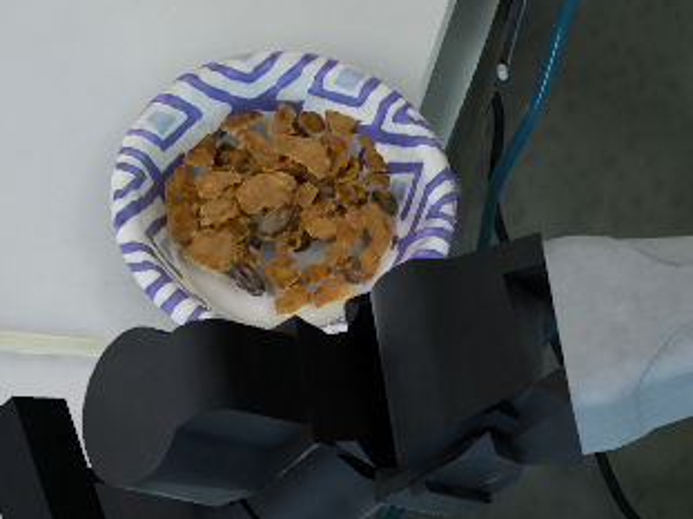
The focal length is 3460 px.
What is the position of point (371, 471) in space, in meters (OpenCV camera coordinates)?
(0.009, 0.076, 1.237)

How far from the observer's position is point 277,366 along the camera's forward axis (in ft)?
3.947

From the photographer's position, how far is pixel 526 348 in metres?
1.193

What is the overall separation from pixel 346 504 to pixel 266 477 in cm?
4.2

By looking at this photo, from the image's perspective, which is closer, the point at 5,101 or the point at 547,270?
the point at 547,270

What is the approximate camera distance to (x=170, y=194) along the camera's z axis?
154.9 cm

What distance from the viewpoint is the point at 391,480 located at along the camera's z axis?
3.973 ft

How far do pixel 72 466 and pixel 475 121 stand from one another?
0.542m

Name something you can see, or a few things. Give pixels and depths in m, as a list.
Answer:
- bran flakes (324, 150): 1.558 m

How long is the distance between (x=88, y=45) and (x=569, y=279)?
18.16 inches

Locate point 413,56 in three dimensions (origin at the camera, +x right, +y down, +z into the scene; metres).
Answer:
(0.031, -0.094, 1.610)

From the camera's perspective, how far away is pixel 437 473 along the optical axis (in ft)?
3.926

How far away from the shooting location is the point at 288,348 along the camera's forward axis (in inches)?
47.66

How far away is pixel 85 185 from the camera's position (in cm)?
156.8

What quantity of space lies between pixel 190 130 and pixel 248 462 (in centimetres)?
37.2

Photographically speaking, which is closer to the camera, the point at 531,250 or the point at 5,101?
the point at 531,250

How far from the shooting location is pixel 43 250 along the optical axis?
155.2cm
